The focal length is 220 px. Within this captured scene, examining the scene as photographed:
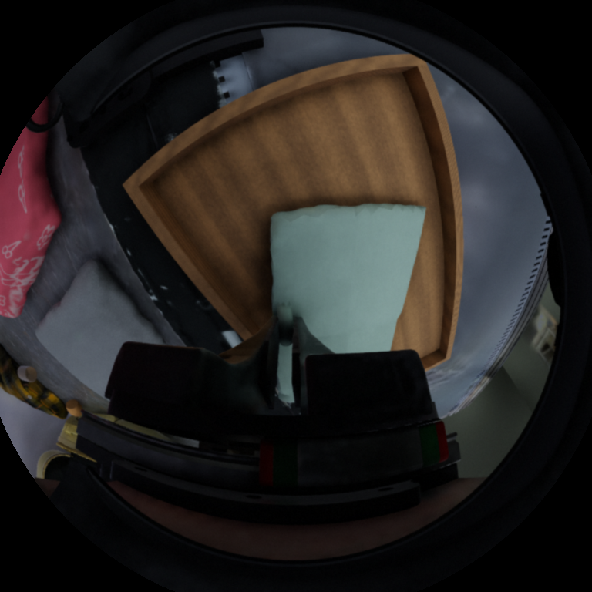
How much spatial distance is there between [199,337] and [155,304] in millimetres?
51

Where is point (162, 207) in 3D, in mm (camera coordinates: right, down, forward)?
(-76, -50, 103)

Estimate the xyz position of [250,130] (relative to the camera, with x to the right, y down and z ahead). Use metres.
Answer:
(-0.024, -0.088, 0.092)

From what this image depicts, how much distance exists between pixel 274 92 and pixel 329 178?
0.058 meters

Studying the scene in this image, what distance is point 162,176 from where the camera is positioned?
0.322 ft

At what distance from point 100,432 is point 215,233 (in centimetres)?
11.9

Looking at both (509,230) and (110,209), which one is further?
(509,230)

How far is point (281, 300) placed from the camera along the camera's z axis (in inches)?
5.51

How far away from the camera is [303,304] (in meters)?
0.144

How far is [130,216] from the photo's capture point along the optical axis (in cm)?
11.7

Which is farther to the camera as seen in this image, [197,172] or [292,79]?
[197,172]

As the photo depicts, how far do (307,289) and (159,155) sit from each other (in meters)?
0.116

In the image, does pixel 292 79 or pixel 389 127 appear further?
pixel 389 127

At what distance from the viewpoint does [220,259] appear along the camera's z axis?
0.445 ft

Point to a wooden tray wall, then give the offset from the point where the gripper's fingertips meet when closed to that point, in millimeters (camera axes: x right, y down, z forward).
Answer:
(192, 137), offset (-41, -86, -67)

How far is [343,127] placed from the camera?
95mm

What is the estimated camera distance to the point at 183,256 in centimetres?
11.3

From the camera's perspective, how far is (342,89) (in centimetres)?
8.1
